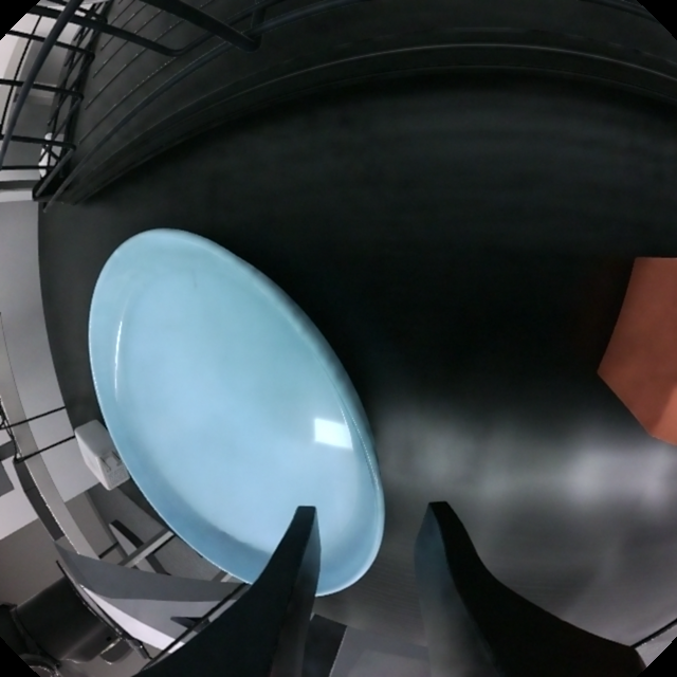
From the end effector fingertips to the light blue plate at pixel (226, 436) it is 3 inches.
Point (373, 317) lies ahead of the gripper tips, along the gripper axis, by 1 inch.
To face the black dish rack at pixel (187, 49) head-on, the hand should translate 2 inches left and 6 inches up.
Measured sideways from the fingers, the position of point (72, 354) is 10 inches left.
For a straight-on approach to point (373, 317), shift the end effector 0 inches right and 2 inches up.
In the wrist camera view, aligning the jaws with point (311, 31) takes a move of 1 inch left and 6 inches up.
